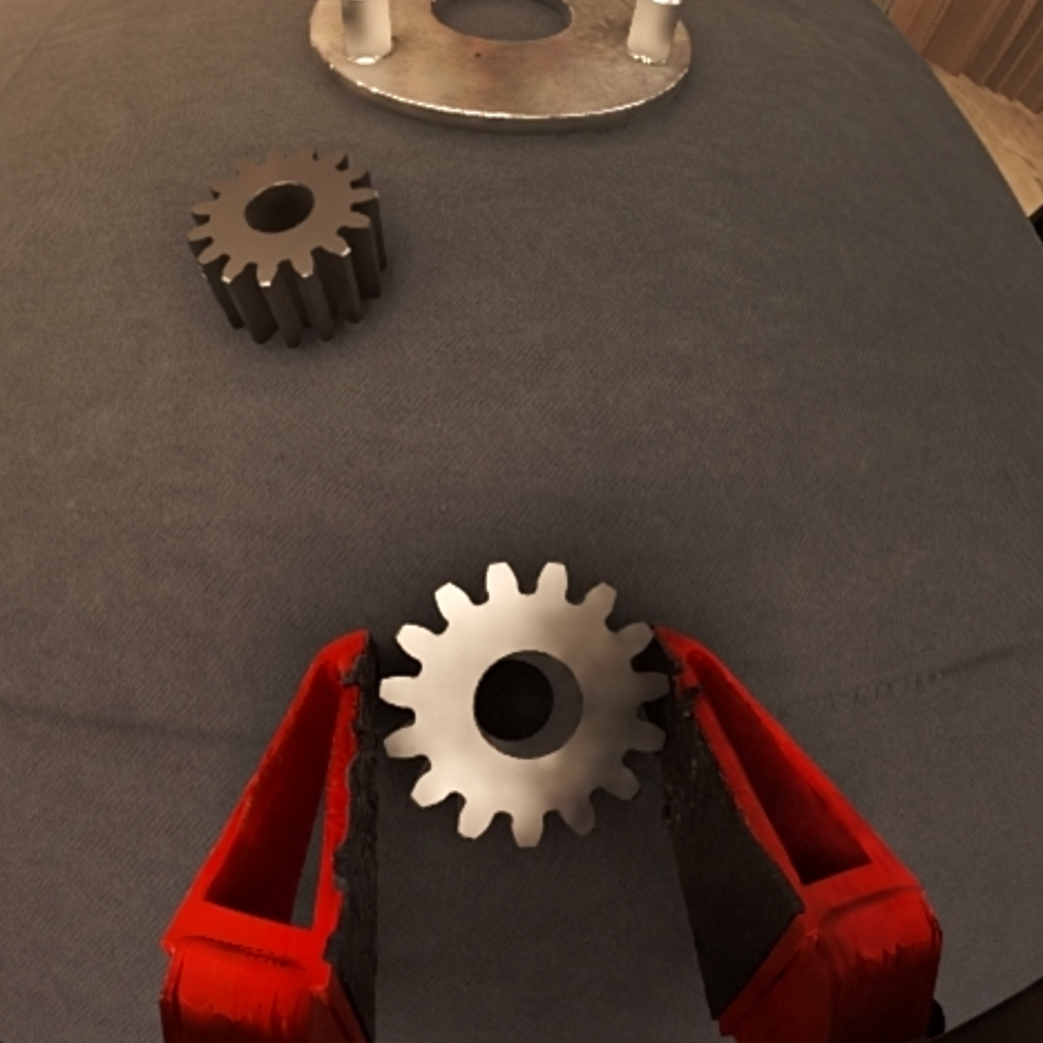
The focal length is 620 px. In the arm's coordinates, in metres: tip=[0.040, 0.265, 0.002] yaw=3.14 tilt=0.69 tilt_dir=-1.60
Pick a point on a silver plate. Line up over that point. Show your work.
Silver plate: pixel (367, 18)
Going straight down, the gripper lands at: (507, 667)
Gap right in the picture ≈ -0.033 m
Gap up in the picture ≈ 0.175 m
Picture right, in the arm's axes = (cos(yaw), sin(yaw)) = (cos(3.14), sin(3.14)) = (-1.000, 0.002)
Picture up, in the arm's axes = (-sin(yaw), cos(yaw)) = (-0.002, -1.000)
Move = gap right × picture right + gap up × picture up = -0.033 × (-1.000, 0.002) + 0.175 × (-0.002, -1.000) = (0.033, -0.175) m
Goal = tip + move = (0.040, 0.265) + (0.033, -0.175) = (0.073, 0.090) m
Distance to move = √(0.033² + (-0.175)²) = 0.178 m
Already lined up (within 0.02 m)? 0.178 ≥ 0.02, so no
